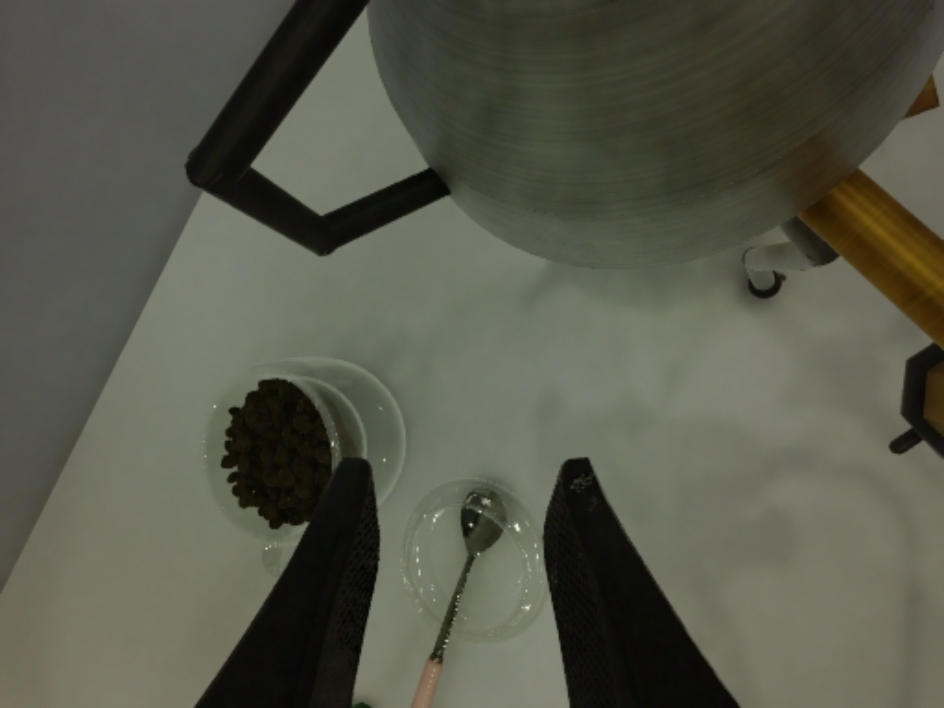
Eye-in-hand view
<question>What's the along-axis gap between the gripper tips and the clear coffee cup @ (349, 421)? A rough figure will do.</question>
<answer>The clear coffee cup @ (349, 421) is 11 centimeters ahead.</answer>
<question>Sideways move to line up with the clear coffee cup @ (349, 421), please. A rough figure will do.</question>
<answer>6 centimeters left to line up with the clear coffee cup @ (349, 421).</answer>
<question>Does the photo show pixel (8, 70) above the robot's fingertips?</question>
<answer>Yes.</answer>
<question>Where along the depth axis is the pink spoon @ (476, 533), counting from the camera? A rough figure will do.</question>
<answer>I'd estimate 31 centimeters.</answer>
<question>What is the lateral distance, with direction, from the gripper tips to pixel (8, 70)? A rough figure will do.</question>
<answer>My estimate is 24 centimeters left.</answer>
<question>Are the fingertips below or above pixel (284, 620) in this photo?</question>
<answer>The fingertips appear above pixel (284, 620) in the photo.</answer>
